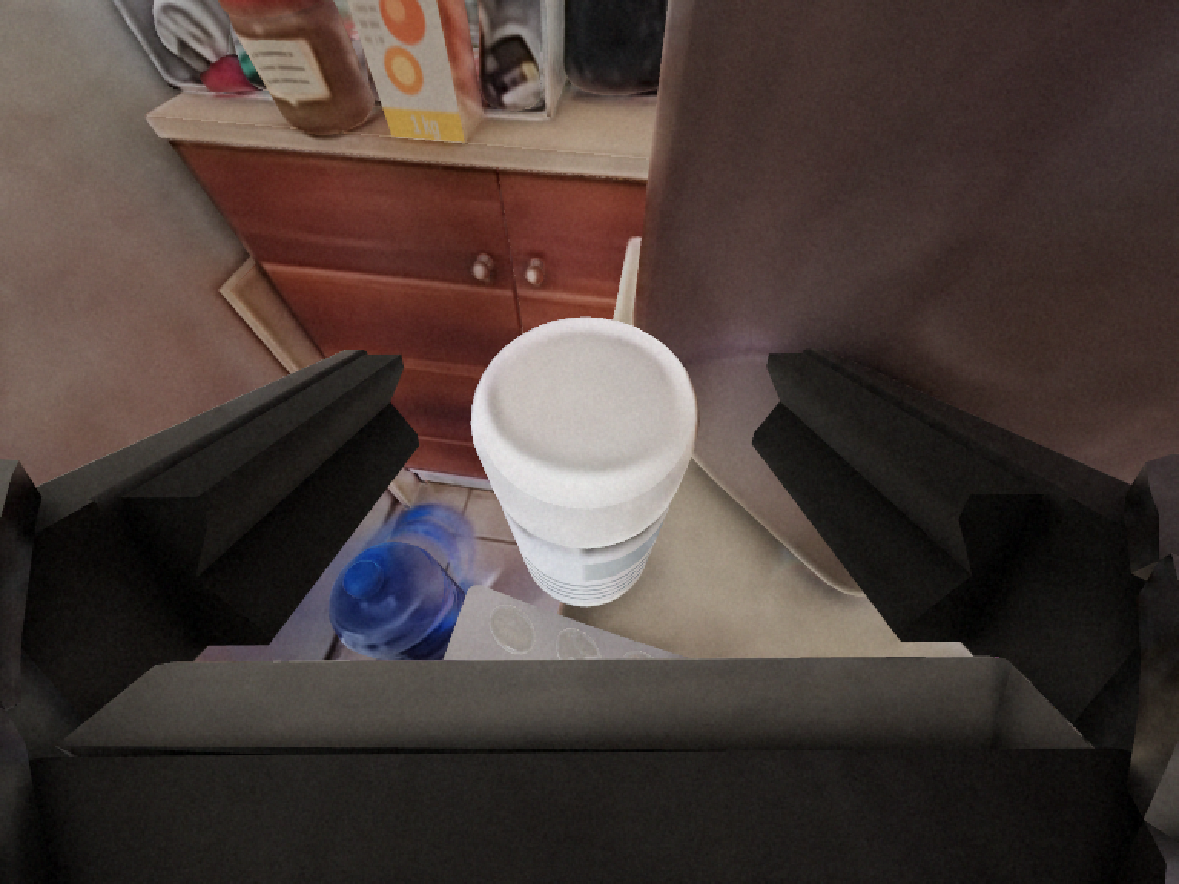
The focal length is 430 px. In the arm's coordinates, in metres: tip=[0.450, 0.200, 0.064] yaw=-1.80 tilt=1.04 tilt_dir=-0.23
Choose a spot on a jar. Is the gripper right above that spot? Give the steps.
Jar: pixel (330, 82)
Where the gripper would land: (585, 425)
Gap right in the image ≈ -0.214 m
Gap up in the image ≈ 0.382 m
Image right, in the arm's axes = (cos(yaw), sin(yaw)) = (cos(-1.80), sin(-1.80)) = (-0.227, -0.974)
Image up, in the arm's axes = (-sin(yaw), cos(yaw)) = (0.974, -0.227)
Move = gap right * image right + gap up * image up = -0.214 * (-0.227, -0.974) + 0.382 * (0.974, -0.227) = (0.421, 0.122) m
New position = tip + move = (0.450, 0.200) + (0.421, 0.122) = (0.871, 0.322) m
Length of the move = sqrt(0.421^2 + 0.122^2) = 0.438 m
Lined up (within 0.02 m)? 0.438 >= 0.02, so no
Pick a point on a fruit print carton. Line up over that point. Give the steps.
Fruit print carton: pixel (442, 80)
Where the gripper would land: (585, 425)
Gap right in the image ≈ -0.116 m
Gap up in the image ≈ 0.365 m
Image right, in the arm's axes = (cos(yaw), sin(yaw)) = (cos(-1.80), sin(-1.80)) = (-0.227, -0.974)
Image up, in the arm's axes = (-sin(yaw), cos(yaw)) = (0.974, -0.227)
Move = gap right * image right + gap up * image up = -0.116 * (-0.227, -0.974) + 0.365 * (0.974, -0.227) = (0.382, 0.030) m
New position = tip + move = (0.450, 0.200) + (0.382, 0.030) = (0.832, 0.230) m
Length of the move = sqrt(0.382^2 + 0.030^2) = 0.383 m
Lined up before the move (within 0.02 m)? 0.383 >= 0.02, so no
